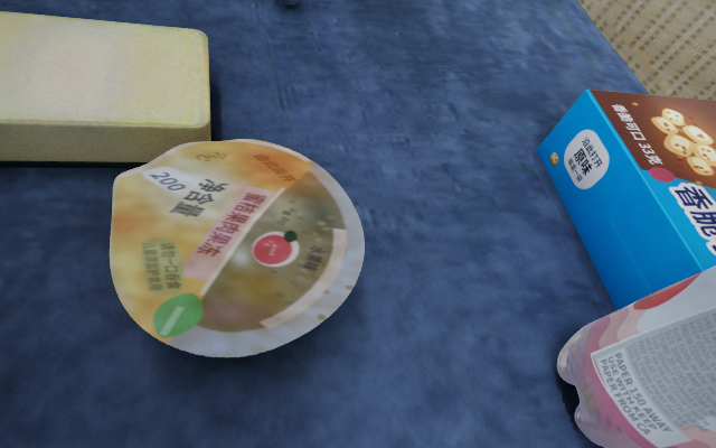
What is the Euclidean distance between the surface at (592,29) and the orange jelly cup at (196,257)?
around 43.7 centimeters
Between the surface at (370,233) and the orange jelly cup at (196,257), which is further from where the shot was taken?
the surface at (370,233)
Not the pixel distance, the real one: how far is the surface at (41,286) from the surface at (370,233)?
around 15.0 centimeters
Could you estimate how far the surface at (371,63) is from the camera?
around 31.8 centimeters
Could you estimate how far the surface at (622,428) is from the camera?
around 18.6 centimeters
